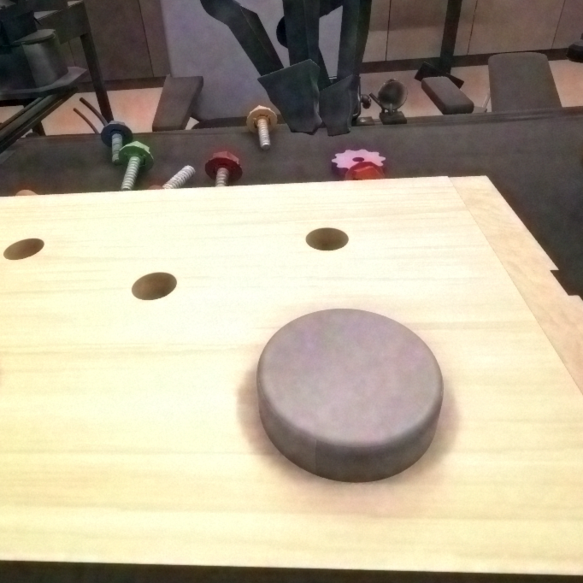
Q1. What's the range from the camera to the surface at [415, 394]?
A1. ~8.1 cm

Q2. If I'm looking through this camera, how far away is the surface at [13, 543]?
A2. ~7.3 cm

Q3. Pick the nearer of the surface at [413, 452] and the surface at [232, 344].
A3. The surface at [413, 452]

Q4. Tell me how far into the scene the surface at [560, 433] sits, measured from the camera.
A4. ~8.7 cm

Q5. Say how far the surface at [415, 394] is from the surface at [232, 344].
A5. ~4.2 cm

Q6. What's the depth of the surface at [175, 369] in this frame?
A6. ~10.0 cm

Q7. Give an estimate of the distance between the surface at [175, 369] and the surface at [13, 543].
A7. ~4.1 cm

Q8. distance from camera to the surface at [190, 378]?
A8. ~9.8 cm

